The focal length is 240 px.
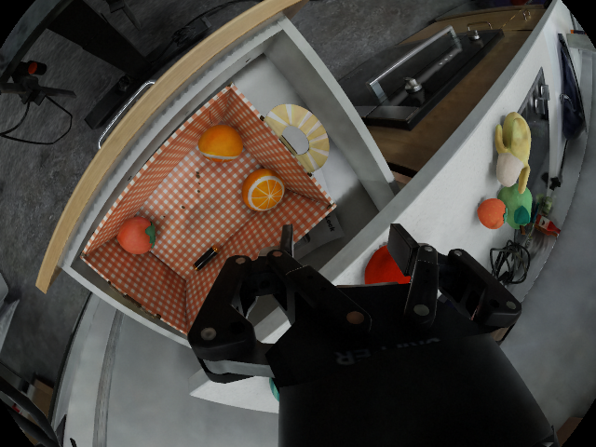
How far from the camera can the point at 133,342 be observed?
0.315 m

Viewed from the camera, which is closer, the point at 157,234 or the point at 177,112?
the point at 177,112

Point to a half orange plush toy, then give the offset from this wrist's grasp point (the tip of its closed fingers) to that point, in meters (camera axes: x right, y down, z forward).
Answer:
[265, 186], offset (-0.071, -0.052, 0.117)

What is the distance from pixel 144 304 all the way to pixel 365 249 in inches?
10.90

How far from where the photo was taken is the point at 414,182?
264mm

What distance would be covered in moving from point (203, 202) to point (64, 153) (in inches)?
40.39

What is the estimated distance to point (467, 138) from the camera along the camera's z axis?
0.245m

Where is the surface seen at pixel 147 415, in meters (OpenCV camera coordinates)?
(-0.223, 0.286, 0.220)

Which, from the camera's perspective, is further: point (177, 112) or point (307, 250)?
point (307, 250)

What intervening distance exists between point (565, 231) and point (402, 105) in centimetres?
79.7

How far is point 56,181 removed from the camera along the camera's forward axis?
68.9 cm

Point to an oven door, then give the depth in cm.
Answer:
(364, 94), 56.0 cm

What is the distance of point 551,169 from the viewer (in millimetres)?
477

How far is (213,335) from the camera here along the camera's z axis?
70mm

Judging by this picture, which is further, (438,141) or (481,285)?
(438,141)

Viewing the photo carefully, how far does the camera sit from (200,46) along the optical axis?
0.148 m

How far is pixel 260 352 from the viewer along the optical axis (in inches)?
2.92

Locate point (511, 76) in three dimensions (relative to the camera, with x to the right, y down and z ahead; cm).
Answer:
(38.0, -26.1, 24.1)

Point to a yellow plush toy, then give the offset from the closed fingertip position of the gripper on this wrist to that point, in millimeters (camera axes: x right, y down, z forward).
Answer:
(515, 155), offset (291, -106, 65)

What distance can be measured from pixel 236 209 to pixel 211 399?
11.52 inches
